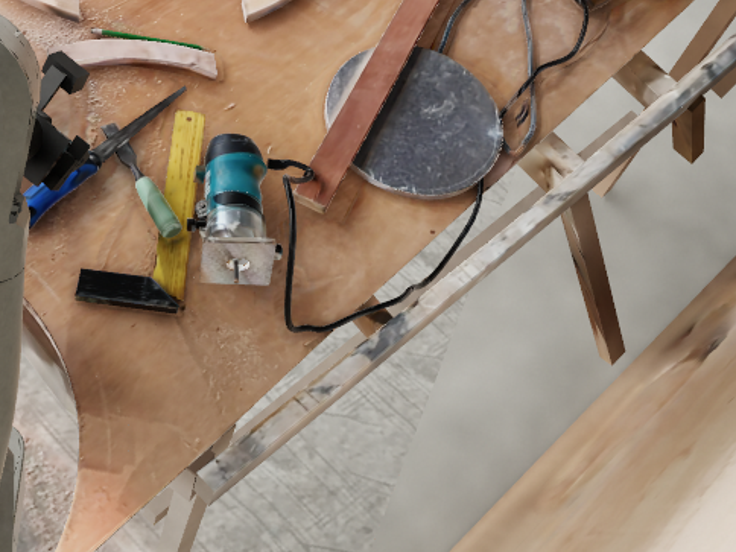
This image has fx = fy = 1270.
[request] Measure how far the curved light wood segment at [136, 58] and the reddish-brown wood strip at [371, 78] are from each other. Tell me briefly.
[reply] ~1.0 feet
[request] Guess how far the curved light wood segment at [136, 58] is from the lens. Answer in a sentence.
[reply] The curved light wood segment at [136, 58] sits about 5.7 feet away.
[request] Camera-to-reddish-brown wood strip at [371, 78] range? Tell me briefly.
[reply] Estimated at 5.9 feet.
